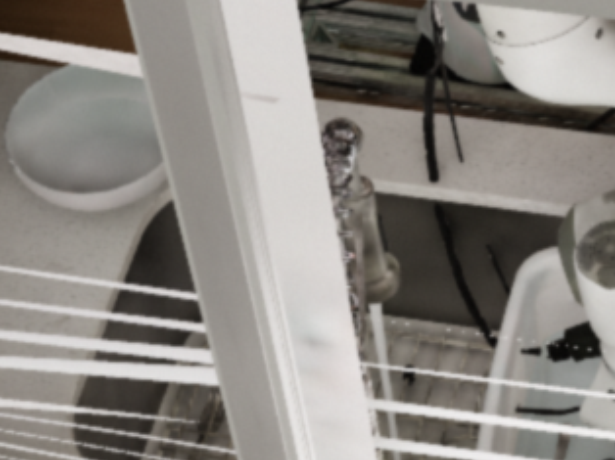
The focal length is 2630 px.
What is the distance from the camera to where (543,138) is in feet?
8.720

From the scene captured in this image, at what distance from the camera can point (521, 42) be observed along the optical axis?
2.310m

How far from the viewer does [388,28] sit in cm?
296.3

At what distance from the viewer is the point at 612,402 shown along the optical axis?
243.7cm

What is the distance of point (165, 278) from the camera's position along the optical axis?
8.998 feet

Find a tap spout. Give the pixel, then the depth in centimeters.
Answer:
(363, 241), 229.1 centimeters

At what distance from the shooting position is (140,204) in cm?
266.5

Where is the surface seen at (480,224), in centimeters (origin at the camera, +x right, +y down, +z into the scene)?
(17.5, -0.6, 265.7)

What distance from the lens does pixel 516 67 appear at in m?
2.332

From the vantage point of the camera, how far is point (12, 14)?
4.151m

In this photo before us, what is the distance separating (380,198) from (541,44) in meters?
0.407

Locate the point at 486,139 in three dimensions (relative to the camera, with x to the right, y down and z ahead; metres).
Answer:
(0.182, -0.092, 2.665)
